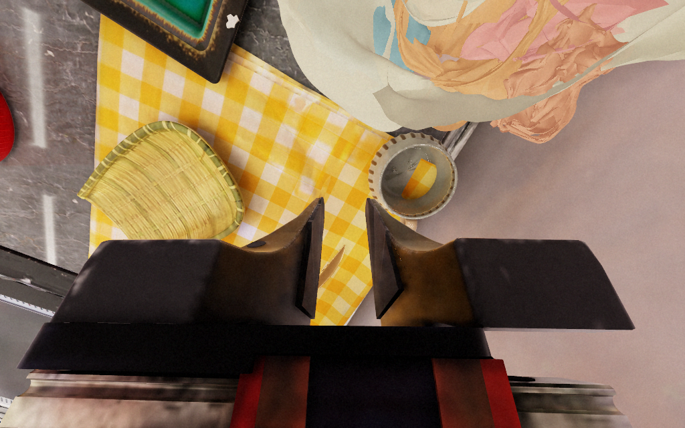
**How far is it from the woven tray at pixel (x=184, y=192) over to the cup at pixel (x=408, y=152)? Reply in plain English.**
distance from the woven tray at pixel (x=184, y=192) to the cup at pixel (x=408, y=152) is roughly 13.0 inches

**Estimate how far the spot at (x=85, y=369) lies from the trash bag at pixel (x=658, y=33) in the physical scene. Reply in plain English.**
The Euclidean distance from the trash bag at pixel (x=658, y=33) to the spot at (x=85, y=369) measures 9.7 inches.

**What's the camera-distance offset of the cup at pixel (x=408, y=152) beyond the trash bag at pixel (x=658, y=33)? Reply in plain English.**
The difference in camera distance, the cup at pixel (x=408, y=152) minus the trash bag at pixel (x=658, y=33), is 7.2 inches.

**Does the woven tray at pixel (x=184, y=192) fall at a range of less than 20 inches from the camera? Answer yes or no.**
Yes

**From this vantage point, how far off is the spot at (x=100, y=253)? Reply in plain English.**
Looking through the camera, the spot at (x=100, y=253) is about 1.4 inches away.

